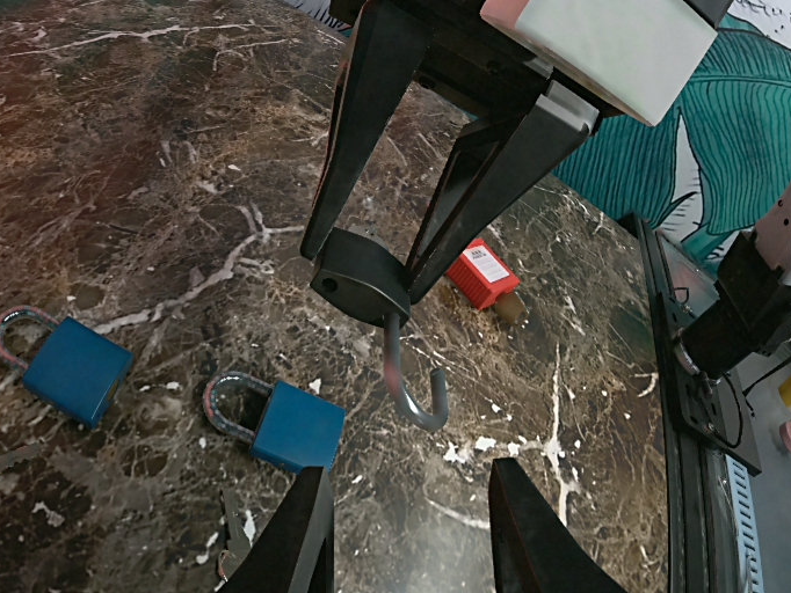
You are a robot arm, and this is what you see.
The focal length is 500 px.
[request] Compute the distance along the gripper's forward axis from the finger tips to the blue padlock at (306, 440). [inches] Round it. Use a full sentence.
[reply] The forward distance from the fingertips along the tool axis to the blue padlock at (306, 440) is 3 in.
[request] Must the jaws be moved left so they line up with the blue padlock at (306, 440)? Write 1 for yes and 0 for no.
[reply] 1
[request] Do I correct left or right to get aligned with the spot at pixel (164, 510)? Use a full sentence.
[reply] The side of the gripper that the spot at pixel (164, 510) is on is the left.
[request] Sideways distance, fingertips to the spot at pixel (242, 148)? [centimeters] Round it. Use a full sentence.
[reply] With respect to the gripper tips, the lateral displacement of the spot at pixel (242, 148) is 11 cm to the left.
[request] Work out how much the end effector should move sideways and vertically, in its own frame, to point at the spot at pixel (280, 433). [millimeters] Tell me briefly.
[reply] Move 52 mm to the left and 69 mm down.
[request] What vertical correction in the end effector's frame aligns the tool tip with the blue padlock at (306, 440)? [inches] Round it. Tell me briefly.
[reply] It's 3 in down.
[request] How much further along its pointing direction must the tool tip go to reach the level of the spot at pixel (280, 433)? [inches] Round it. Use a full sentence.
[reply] The fingertips would draw level with the spot at pixel (280, 433) after a forward move of 3 in.
